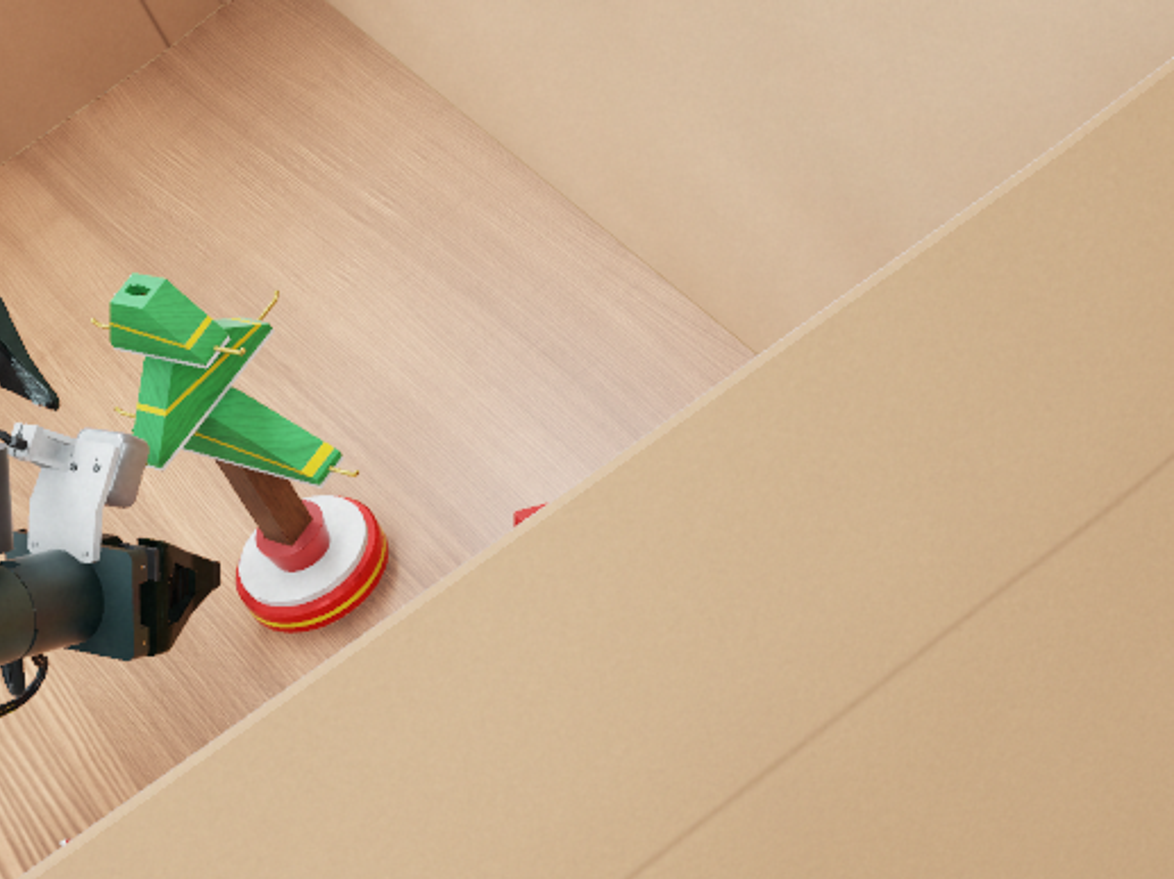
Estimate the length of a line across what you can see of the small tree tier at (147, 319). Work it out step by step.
Physical span ≈ 7.2 cm
Opposite edges: (117, 293), (202, 367)
Apparent span = sqrt((202 - 117)^2 + (367 - 293)^2) = 113 px
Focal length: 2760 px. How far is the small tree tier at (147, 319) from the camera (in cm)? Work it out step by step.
Distance = focal length * physical span / apparent span = 2760 * 7.2 / 113 = 175.9 cm
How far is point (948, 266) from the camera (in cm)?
81.9
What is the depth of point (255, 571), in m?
1.92
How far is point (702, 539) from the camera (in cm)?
82.3
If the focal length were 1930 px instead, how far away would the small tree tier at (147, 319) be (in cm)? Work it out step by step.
Distance = focal length * physical span / apparent span = 1930 * 7.2 / 113 = 123.0 cm
